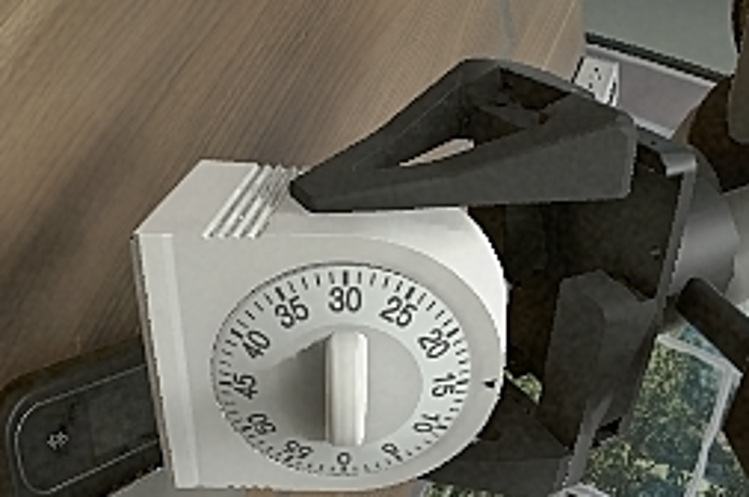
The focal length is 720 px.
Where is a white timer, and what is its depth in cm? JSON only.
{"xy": [270, 394], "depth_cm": 17.3}
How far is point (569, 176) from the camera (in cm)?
15.7
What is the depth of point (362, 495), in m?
0.632
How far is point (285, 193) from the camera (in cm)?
17.1
